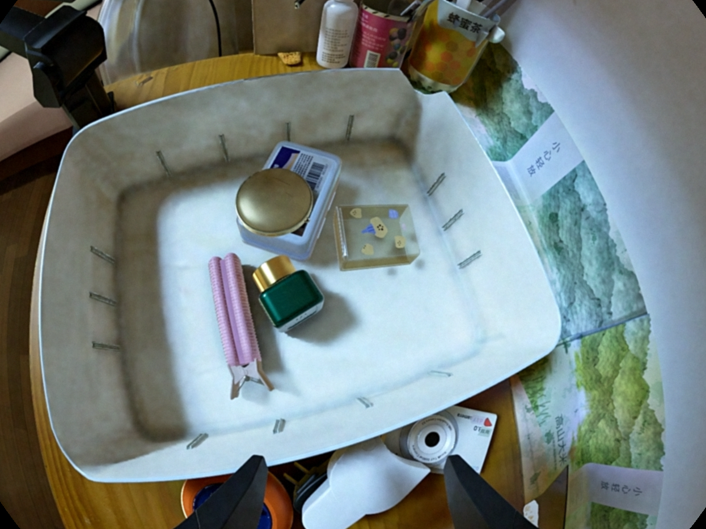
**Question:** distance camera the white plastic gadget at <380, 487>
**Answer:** 15 centimeters

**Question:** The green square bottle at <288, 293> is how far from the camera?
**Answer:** 19 centimeters

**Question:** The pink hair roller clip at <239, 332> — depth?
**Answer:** 19 centimeters

